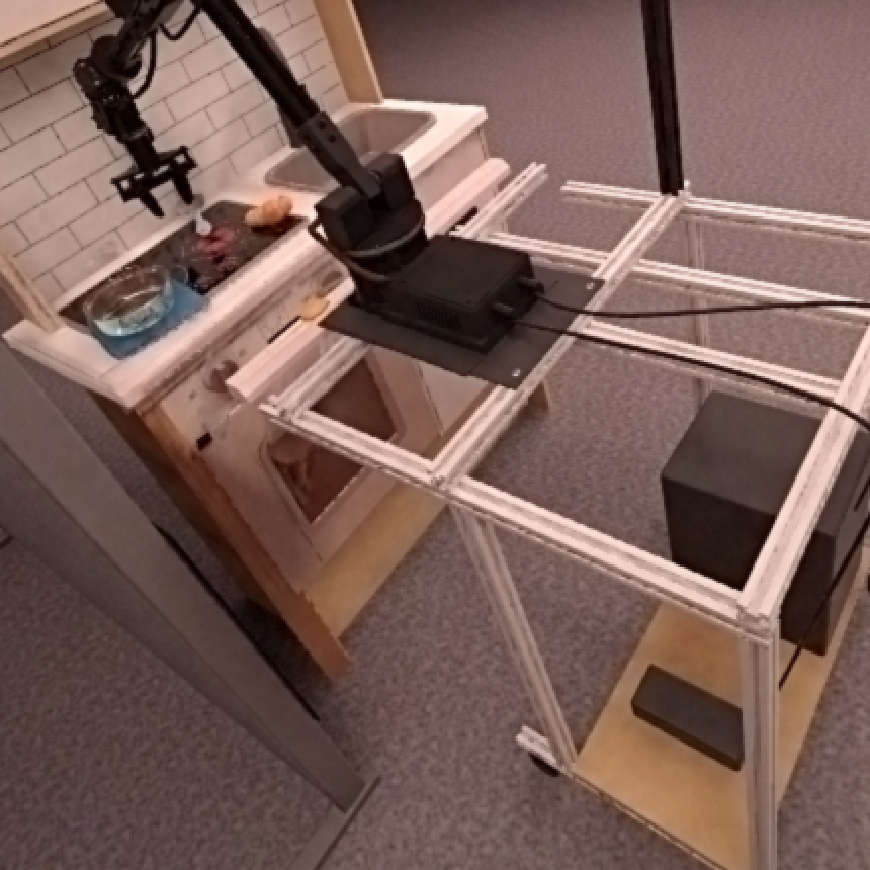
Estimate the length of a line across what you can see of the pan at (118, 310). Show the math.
Physical span: about 9.6 cm
Opposite edges: (99, 326), (167, 272)
Apparent span = sqrt((167 - 99)^2 + (326 - 272)^2) = 87 px
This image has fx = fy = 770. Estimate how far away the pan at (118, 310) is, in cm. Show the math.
Depth = focal length * physical span / apparent span = 770 * 9.6 / 87 = 85.0 cm
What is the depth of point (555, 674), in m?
1.127
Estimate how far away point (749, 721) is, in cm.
56.7
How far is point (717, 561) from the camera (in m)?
0.972
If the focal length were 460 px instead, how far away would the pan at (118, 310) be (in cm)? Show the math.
Depth = focal length * physical span / apparent span = 460 * 9.6 / 87 = 50.8 cm
